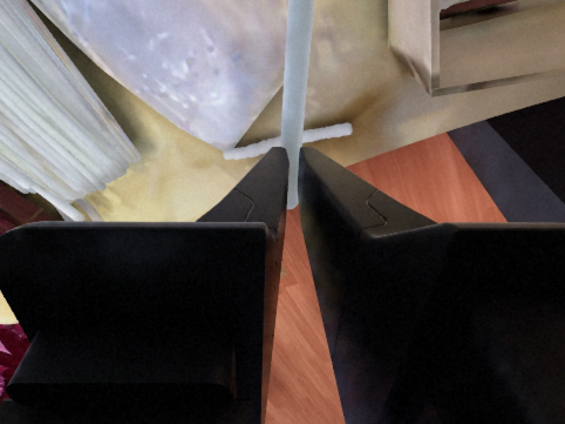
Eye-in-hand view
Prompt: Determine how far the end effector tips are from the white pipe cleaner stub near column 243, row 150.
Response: About 0.106 metres.

